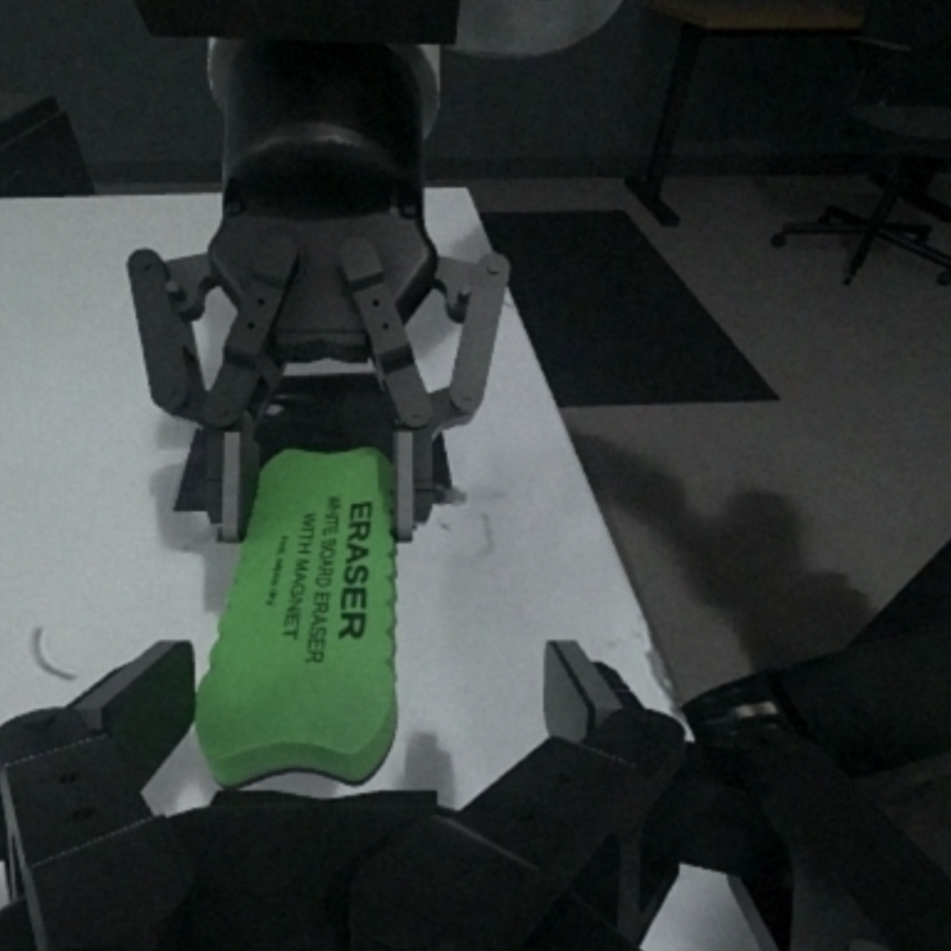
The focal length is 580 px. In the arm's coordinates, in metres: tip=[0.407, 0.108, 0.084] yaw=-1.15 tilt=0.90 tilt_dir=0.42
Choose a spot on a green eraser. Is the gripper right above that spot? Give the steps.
Green eraser: pixel (334, 660)
Spot straight below the gripper: (374, 689)
Error right in the picture ≈ -0.012 m
Error up in the picture ≈ 0.010 m
Picture right, in the arm's axes = (cos(yaw), sin(yaw)) = (cos(-1.15), sin(-1.15)) = (0.408, -0.913)
Picture up, in the arm's axes = (-sin(yaw), cos(yaw)) = (0.913, 0.408)
Move = error right × picture right + error up × picture up = -0.012 × (0.408, -0.913) + 0.010 × (0.913, 0.408) = (0.004, 0.015) m
Goal = tip + move = (0.407, 0.108) + (0.004, 0.015) = (0.411, 0.123) m
Length of the move = √(0.004² + 0.015²) = 0.016 m
Lined up (within 0.02 m)? 0.016 < 0.02, so yes
